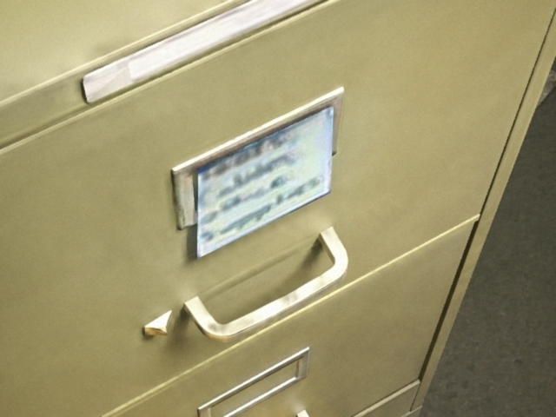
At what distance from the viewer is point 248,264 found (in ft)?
2.04

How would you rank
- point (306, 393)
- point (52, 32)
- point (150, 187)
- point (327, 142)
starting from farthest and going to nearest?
point (306, 393) > point (327, 142) > point (150, 187) > point (52, 32)

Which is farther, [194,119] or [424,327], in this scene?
[424,327]

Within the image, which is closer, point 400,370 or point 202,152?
point 202,152

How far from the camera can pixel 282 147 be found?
0.53 metres

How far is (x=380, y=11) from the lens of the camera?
1.587 ft

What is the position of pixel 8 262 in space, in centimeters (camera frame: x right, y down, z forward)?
(-11.5, 2.3, 48.4)

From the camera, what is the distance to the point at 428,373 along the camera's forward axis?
40.41 inches

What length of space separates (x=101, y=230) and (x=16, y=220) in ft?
0.17

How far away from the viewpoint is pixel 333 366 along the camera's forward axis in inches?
33.98

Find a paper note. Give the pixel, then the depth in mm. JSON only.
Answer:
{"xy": [279, 184], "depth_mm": 552}

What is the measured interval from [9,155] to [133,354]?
23.5 cm

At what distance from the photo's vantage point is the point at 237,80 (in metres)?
0.47

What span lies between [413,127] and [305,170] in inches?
2.90

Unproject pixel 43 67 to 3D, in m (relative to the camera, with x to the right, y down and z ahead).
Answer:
(-0.084, -0.051, 0.406)

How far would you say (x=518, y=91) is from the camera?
631 mm

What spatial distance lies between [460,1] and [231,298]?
22.5 cm

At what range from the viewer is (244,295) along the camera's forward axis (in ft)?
2.14
